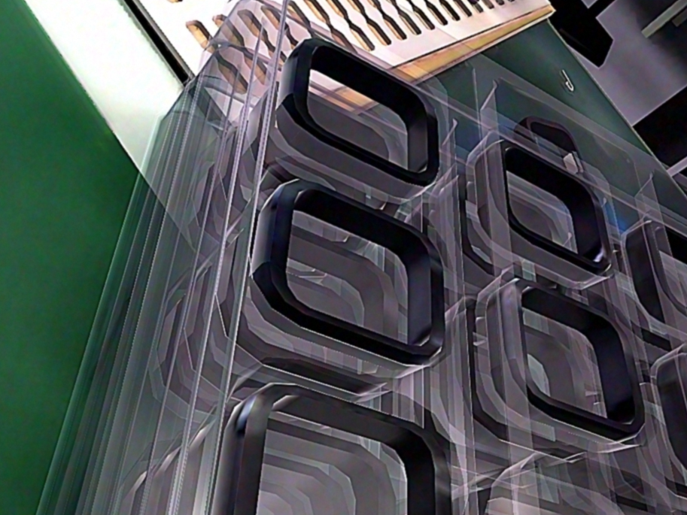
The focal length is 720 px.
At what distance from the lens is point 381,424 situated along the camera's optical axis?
6.13 inches

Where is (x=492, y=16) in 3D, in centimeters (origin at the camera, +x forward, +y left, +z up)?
(43.1, -8.9, 14.4)

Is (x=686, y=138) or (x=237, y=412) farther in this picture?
(x=686, y=138)

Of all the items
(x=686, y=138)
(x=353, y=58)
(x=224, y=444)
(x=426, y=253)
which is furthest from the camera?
(x=686, y=138)

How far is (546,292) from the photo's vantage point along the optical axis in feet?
0.688

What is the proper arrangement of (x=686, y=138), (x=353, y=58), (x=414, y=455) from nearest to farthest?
(x=414, y=455), (x=353, y=58), (x=686, y=138)

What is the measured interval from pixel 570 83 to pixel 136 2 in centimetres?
29.1

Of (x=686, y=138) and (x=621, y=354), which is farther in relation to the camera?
(x=686, y=138)

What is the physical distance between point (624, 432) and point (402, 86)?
11.9cm

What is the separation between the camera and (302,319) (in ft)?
0.517

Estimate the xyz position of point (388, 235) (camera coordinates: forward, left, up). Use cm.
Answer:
(19.2, -1.2, 0.6)

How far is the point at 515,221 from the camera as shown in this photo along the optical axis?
0.716ft

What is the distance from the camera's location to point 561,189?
0.255m

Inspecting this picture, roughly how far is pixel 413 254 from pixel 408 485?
0.061 meters

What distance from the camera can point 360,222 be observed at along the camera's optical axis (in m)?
0.188

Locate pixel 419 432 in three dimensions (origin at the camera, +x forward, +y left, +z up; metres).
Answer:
(0.158, -0.017, -0.038)

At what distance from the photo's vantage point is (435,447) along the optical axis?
0.159 m

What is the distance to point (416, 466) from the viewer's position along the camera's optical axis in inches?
6.33

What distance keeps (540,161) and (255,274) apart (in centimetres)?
12.5

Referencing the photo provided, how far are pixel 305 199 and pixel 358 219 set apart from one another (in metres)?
0.016

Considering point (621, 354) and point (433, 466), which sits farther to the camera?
point (621, 354)

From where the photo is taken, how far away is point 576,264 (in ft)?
0.749
